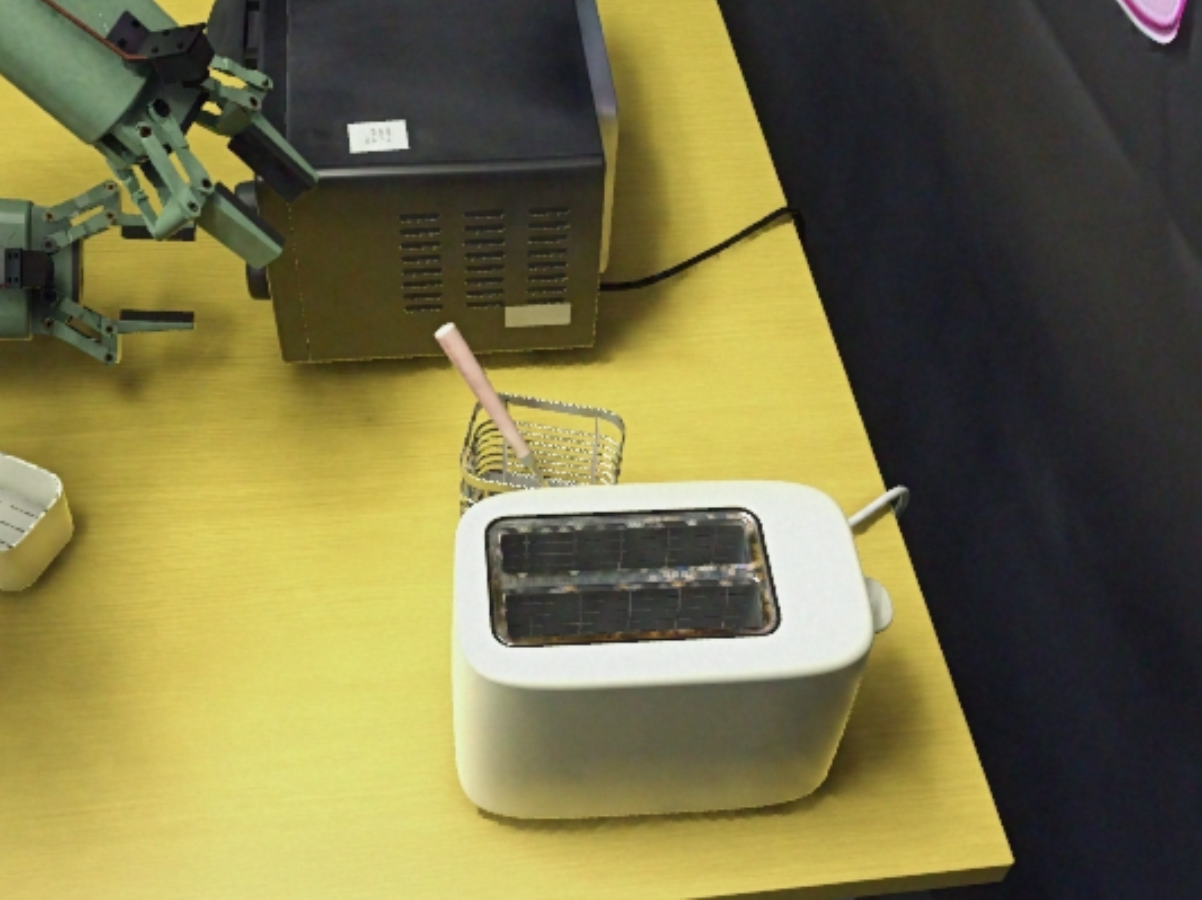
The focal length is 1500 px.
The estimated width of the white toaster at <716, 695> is 222 millimeters.
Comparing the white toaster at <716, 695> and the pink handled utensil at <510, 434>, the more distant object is the pink handled utensil.
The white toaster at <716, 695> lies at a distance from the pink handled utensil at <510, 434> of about 253 millimeters.
